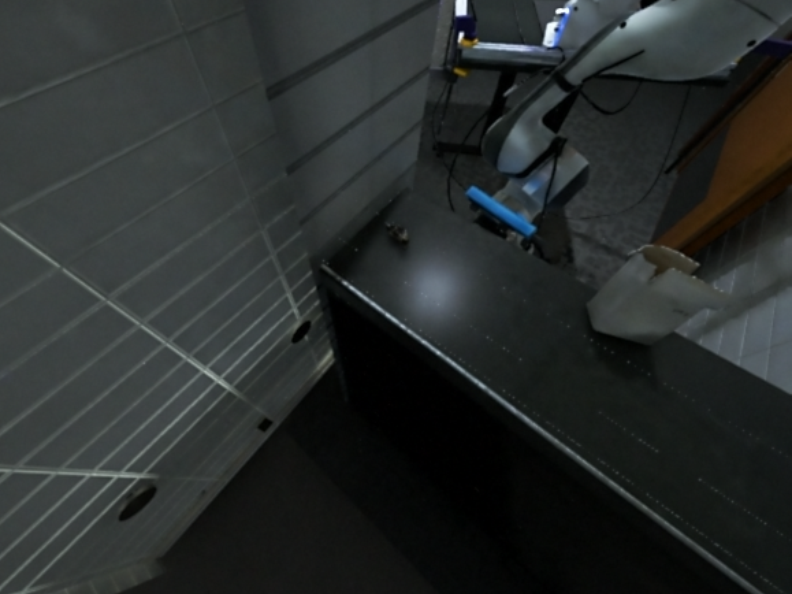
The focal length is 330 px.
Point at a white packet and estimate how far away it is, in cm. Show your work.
Position in the image: (665, 286)
Endpoints: (633, 250), (674, 330)
Size in pixels = sqrt((674 - 633)^2 + (330 - 250)^2) = 90 px
Physical size ≈ 9.8 cm
Depth = focal length * physical size / size in pixels = 330 * 9.8 / 90 = 35.9 cm
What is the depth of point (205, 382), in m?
0.683
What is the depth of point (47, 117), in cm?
27.7
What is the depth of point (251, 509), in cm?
112.3
